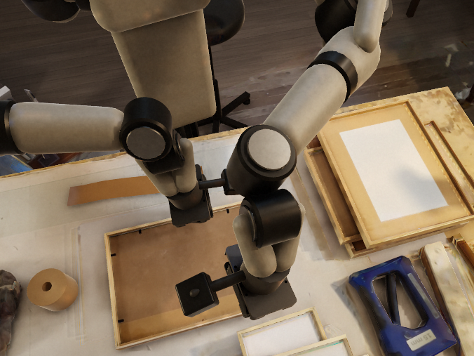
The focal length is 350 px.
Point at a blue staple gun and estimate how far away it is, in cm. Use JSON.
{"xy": [395, 352], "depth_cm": 59.0}
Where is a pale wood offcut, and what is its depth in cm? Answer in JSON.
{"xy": [461, 316], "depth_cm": 61.5}
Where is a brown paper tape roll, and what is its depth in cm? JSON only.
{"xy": [53, 293], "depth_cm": 61.0}
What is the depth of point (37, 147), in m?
0.414
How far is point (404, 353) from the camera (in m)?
0.590
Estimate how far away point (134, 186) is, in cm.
75.4
